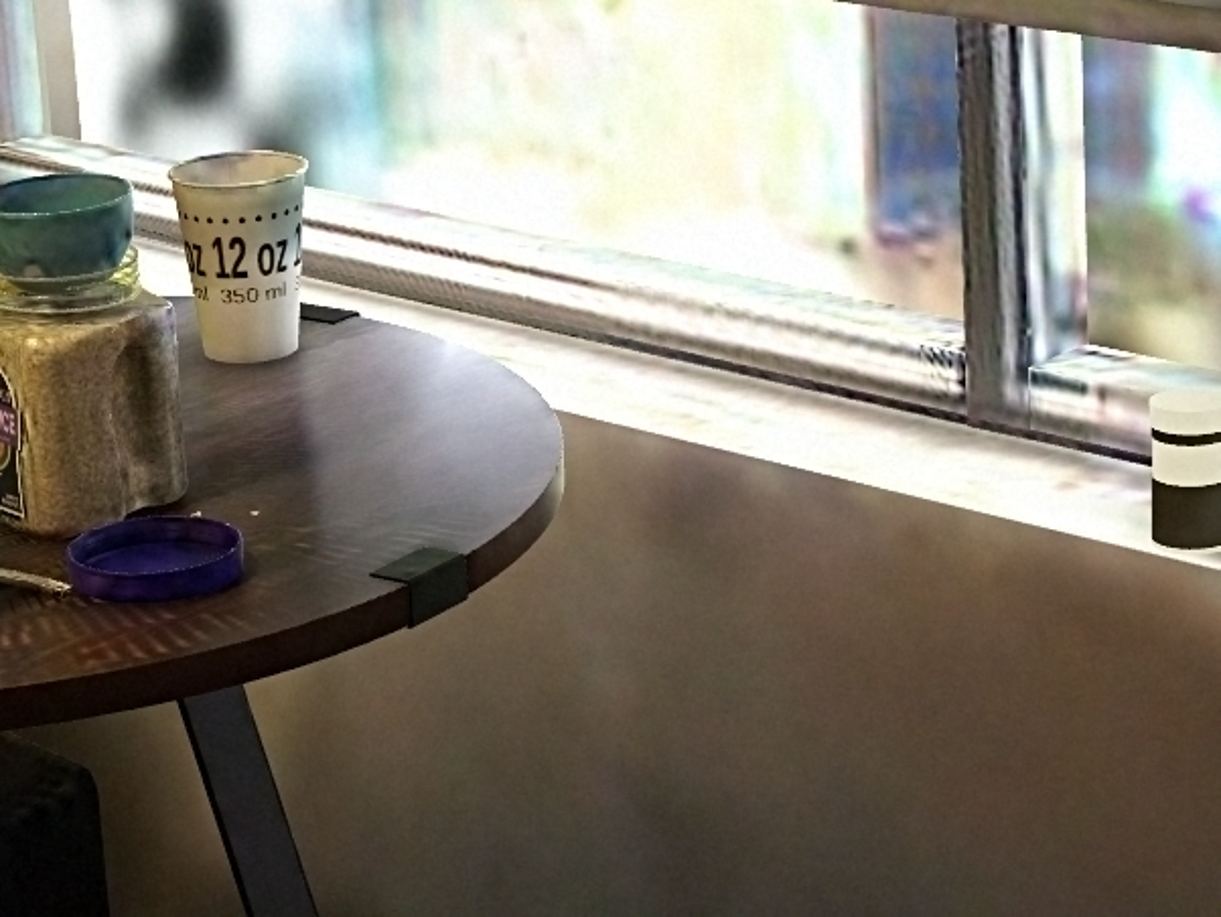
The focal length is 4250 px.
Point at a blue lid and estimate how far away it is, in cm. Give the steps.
Location: (171, 542)
Edges: (67, 558), (242, 558)
Apparent size = 242 − 67 = 175 px
Actual size ≈ 9.6 cm
Depth = focal length × actual size / apparent size = 4250 × 9.6 / 175 = 233.1 cm
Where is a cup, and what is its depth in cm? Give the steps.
Location: (242, 191)
Edges: (237, 152), (237, 363)
Apparent size = 363 − 152 = 211 px
Actual size ≈ 14.3 cm
Depth = focal length × actual size / apparent size = 4250 × 14.3 / 211 = 288.0 cm
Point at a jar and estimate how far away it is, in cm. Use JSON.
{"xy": [31, 388], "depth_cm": 239.8}
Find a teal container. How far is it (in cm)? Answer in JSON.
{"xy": [21, 224], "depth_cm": 239.4}
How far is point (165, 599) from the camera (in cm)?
231.5
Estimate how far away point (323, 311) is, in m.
2.846
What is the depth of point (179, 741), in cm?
372.6
